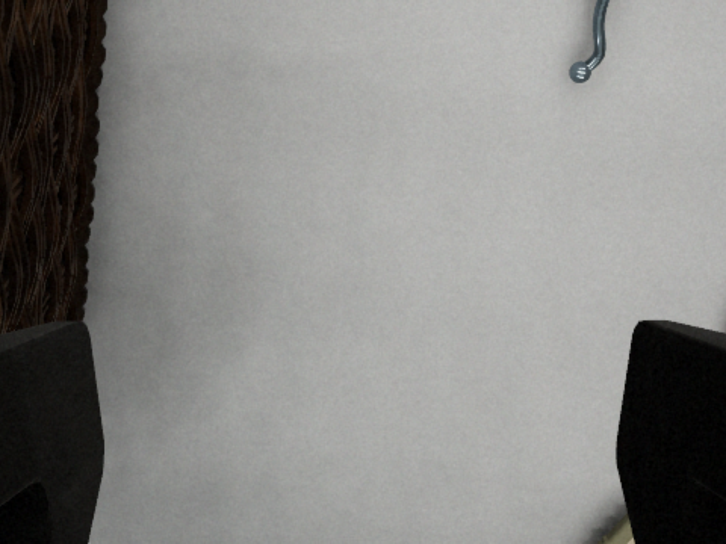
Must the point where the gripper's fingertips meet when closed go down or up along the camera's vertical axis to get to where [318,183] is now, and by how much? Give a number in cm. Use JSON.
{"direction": "up", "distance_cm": 3.3}

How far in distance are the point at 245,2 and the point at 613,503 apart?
0.589ft

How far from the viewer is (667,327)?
0.233 feet

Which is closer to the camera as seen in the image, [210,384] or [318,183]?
[318,183]

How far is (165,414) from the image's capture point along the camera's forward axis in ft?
0.86

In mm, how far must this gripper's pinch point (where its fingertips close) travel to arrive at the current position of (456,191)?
160

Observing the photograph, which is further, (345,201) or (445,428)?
(445,428)

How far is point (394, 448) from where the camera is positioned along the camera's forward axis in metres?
0.27

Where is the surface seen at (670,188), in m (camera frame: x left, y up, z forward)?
(-0.078, 0.021, 0.236)

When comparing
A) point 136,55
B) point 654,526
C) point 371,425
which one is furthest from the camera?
point 371,425

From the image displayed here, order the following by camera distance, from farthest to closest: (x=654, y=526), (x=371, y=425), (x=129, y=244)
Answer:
(x=371, y=425) → (x=129, y=244) → (x=654, y=526)

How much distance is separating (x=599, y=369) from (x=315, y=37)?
0.394 feet

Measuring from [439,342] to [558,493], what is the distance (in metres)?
0.06

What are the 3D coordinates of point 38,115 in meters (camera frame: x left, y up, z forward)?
(0.063, 0.030, 0.177)

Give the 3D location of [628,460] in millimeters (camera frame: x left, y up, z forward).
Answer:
(-23, -16, 79)

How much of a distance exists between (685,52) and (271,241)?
11.2cm

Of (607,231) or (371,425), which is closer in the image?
(607,231)

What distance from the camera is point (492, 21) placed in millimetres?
217

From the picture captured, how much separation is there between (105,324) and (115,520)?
67 millimetres

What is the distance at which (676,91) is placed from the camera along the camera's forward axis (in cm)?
22.6

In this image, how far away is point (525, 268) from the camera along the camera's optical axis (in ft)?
0.80

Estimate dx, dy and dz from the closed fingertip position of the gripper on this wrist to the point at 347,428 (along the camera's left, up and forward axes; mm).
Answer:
(4, -35, 185)

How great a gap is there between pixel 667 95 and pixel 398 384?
10.4 centimetres

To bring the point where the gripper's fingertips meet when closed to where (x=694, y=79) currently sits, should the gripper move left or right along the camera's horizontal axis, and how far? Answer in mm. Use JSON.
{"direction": "right", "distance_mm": 80}

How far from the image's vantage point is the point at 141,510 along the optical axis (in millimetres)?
276

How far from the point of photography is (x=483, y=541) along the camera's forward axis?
28.4 cm

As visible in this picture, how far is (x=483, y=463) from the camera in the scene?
0.27m
